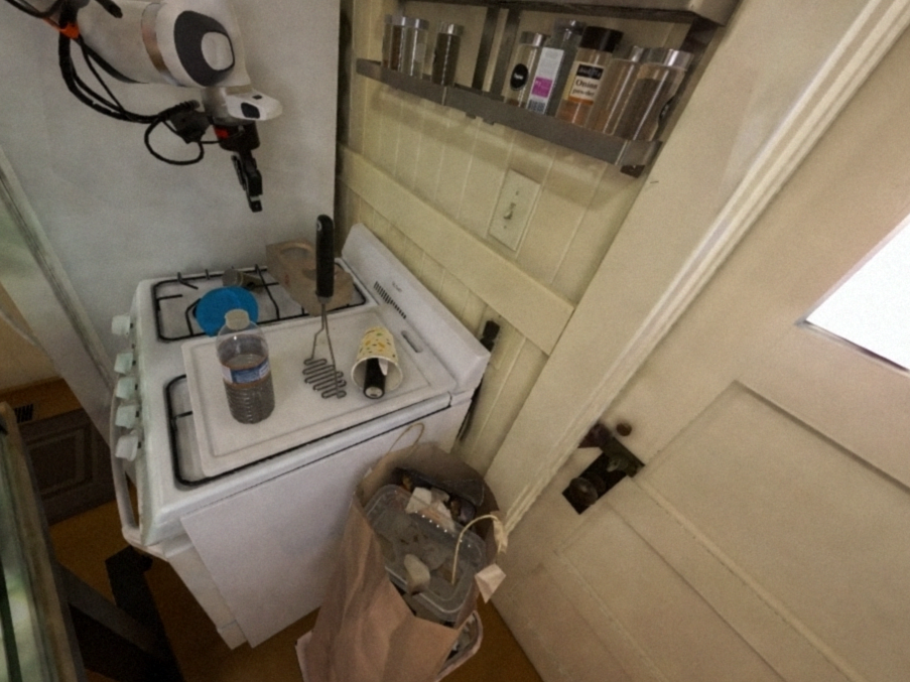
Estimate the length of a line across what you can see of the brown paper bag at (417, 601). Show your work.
Actual size ≈ 24.2 cm
Edges: (339, 549), (460, 630)
Apparent size = sqrt((460 - 339)^2 + (630 - 549)^2) = 146 px
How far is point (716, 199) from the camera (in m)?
0.367
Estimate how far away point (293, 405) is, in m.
0.594
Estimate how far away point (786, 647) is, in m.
0.533
